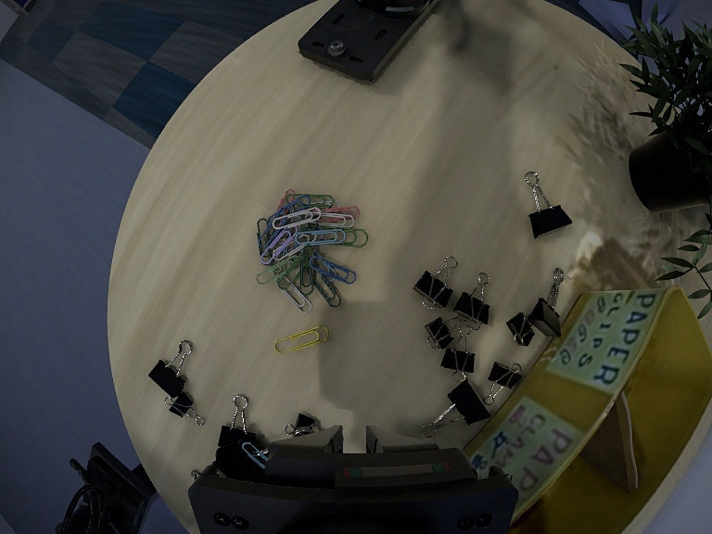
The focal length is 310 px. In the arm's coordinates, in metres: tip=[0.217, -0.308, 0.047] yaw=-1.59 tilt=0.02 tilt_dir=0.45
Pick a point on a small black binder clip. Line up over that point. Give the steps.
Small black binder clip: at (432, 292)
Where the gripper would land: (355, 407)
Error right in the picture ~ 0.051 m
Error up in the picture ~ 0.084 m
Picture right, in the arm's axes = (cos(yaw), sin(yaw)) = (cos(-1.59), sin(-1.59)) = (-0.019, -1.000)
Picture up, in the arm's axes = (-sin(yaw), cos(yaw)) = (1.000, -0.019)
Move = error right * picture right + error up * picture up = 0.051 * (-0.019, -1.000) + 0.084 * (1.000, -0.019) = (0.083, -0.053) m
New position = tip + move = (0.217, -0.308) + (0.083, -0.053) = (0.300, -0.361) m
Distance to move = sqrt(0.083**2 + (-0.053)**2) = 0.098 m
Lined up before the move (within 0.02 m)? 0.098 >= 0.02, so no
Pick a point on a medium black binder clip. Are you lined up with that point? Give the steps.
Medium black binder clip: at (553, 220)
Where the gripper would land: (355, 407)
Error right in the picture ~ 0.151 m
Error up in the picture ~ 0.137 m
Picture right, in the arm's axes = (cos(yaw), sin(yaw)) = (cos(-1.59), sin(-1.59)) = (-0.019, -1.000)
Picture up, in the arm's axes = (-sin(yaw), cos(yaw)) = (1.000, -0.019)
Move = error right * picture right + error up * picture up = 0.151 * (-0.019, -1.000) + 0.137 * (1.000, -0.019) = (0.134, -0.154) m
New position = tip + move = (0.217, -0.308) + (0.134, -0.154) = (0.351, -0.462) m
Distance to move = sqrt(0.134**2 + (-0.154)**2) = 0.204 m
Lined up (within 0.02 m)? 0.204 >= 0.02, so no
